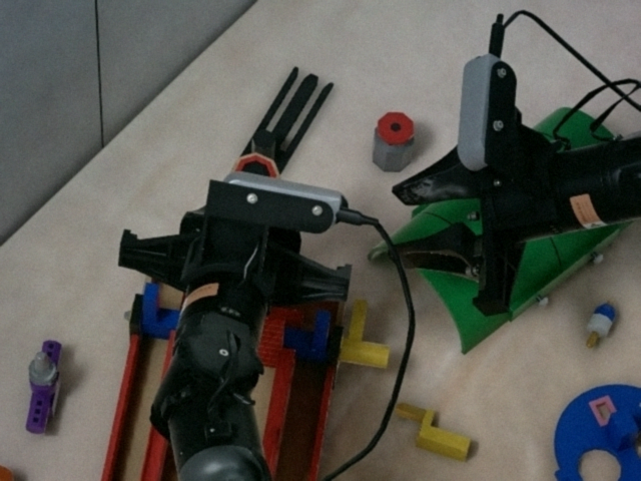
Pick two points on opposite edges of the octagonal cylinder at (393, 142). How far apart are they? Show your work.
Actual span ≈ 3.2 cm
Edges: (372, 142), (413, 142)
Span in pixels = 413 - 372 = 41 px
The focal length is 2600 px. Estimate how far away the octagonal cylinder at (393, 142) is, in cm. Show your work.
Depth = focal length · actual span / span in pixels = 2600 · 3.2 / 41 = 202.9 cm
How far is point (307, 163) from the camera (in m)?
2.080
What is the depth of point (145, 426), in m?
1.946
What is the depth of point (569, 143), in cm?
184.4
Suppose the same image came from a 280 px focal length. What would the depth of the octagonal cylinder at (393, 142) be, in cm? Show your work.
Depth = focal length · actual span / span in pixels = 280 · 3.2 / 41 = 21.9 cm
